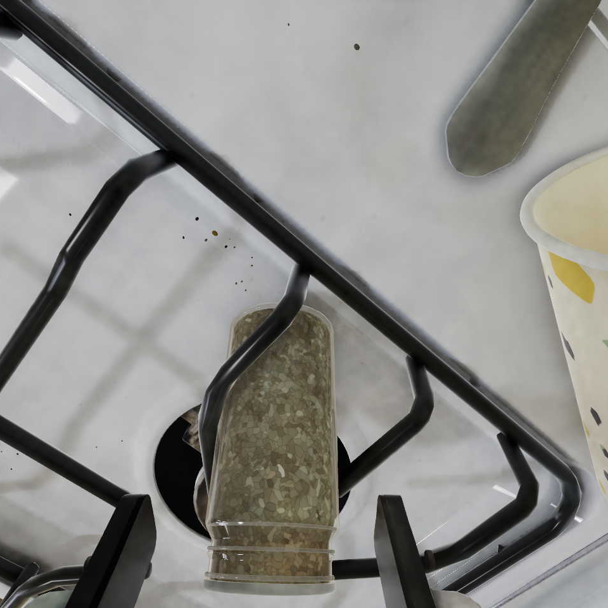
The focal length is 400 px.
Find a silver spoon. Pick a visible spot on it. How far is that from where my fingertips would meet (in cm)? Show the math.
Where the fingertips would meet: pixel (266, 496), depth ≈ 12.8 cm
Silver spoon: pixel (508, 99), depth ≈ 11.5 cm
Ahead = object depth − fingertip depth = 11.5 − 12.8 = -1.3 cm
Right of the fingertips ≈ 7.1 cm
Down from the fingertips ≈ -12.1 cm
Distance = √(ahead² + right² + down²) = √((-1.3)² + 7.1² + (-12.1)²) = 14.1 cm
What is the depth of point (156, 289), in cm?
17.1
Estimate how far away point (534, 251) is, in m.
0.14
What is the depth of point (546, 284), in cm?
14.1
